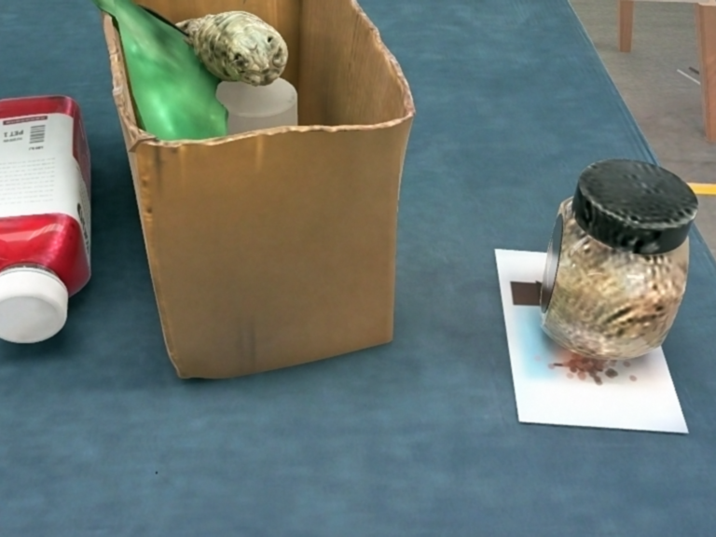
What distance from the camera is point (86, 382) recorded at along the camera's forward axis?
1.414ft

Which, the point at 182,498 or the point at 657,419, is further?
the point at 657,419

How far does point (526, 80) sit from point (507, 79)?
17 millimetres

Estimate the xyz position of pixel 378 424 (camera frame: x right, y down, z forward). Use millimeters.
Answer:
(11, 83, 417)

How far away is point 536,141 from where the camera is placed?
24.93 inches

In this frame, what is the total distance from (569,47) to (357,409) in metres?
0.498

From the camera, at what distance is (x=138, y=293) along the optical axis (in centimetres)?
48.4

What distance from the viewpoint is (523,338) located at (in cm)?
46.4

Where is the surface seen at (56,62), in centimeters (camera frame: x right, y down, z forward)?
(-26.0, -17.7, 69.0)

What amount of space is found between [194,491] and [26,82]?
430 mm

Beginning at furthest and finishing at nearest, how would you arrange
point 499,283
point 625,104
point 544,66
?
point 544,66 → point 625,104 → point 499,283

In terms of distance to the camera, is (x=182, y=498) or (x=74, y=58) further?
(x=74, y=58)

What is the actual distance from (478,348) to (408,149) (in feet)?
0.695

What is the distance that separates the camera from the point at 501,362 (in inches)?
17.82

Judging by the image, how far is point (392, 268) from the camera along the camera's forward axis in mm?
417

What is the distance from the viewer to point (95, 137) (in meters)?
0.608

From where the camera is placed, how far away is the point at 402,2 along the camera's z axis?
824 mm
